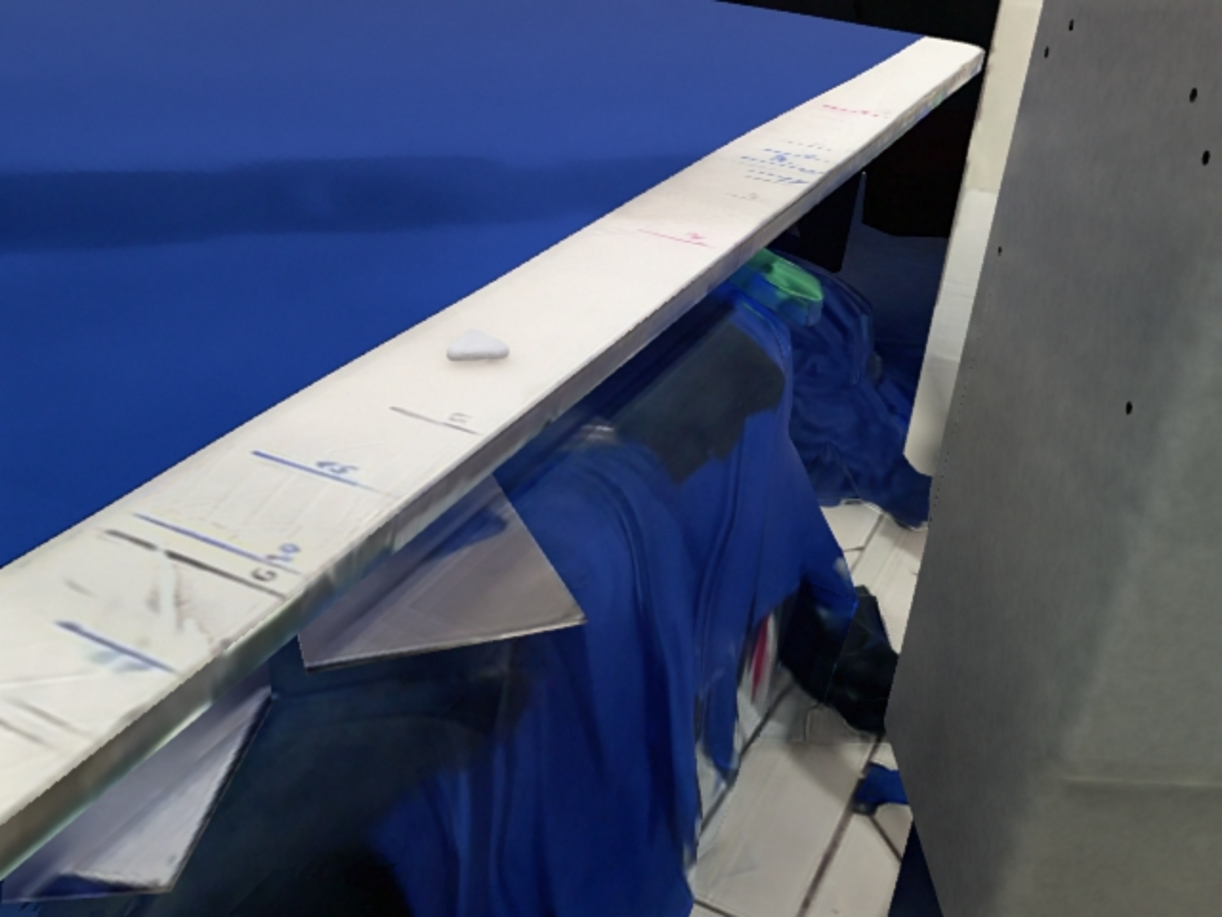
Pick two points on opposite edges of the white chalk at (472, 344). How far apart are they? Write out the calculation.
True size ≈ 2.4 cm
Opposite edges: (450, 344), (505, 344)
Size in pixels = 505 - 450 = 55 px
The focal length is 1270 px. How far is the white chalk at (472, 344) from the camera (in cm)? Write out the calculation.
Depth = focal length × true size / size in pixels = 1270 × 2.4 / 55 = 55.4 cm
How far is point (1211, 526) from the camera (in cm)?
37.4
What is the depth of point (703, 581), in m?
1.228
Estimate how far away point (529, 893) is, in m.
1.023
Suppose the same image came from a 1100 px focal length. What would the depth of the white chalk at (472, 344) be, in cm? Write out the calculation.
Depth = focal length × true size / size in pixels = 1100 × 2.4 / 55 = 48.0 cm
